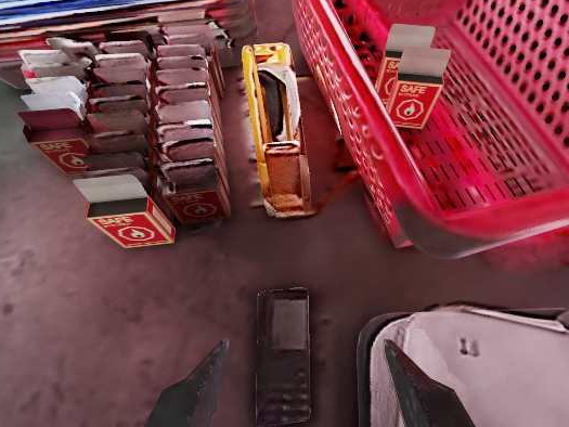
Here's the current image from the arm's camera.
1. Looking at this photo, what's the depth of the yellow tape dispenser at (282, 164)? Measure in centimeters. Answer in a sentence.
Relative to the camera, the yellow tape dispenser at (282, 164) sits at a depth of 30.7 cm.
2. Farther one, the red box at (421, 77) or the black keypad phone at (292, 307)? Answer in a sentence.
Given the red box at (421, 77) and the black keypad phone at (292, 307), the farther one from the lens is the red box.
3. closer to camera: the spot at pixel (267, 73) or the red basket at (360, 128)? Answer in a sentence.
Of the spot at pixel (267, 73) and the red basket at (360, 128), the camera is closer to the red basket at (360, 128).
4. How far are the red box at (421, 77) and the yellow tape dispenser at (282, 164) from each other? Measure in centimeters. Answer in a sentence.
A string stretched from the red box at (421, 77) to the yellow tape dispenser at (282, 164) would measure 23.2 cm.
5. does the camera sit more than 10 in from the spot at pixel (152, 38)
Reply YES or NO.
YES
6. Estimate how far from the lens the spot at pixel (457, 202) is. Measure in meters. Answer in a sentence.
The spot at pixel (457, 202) is at a depth of 0.382 m.
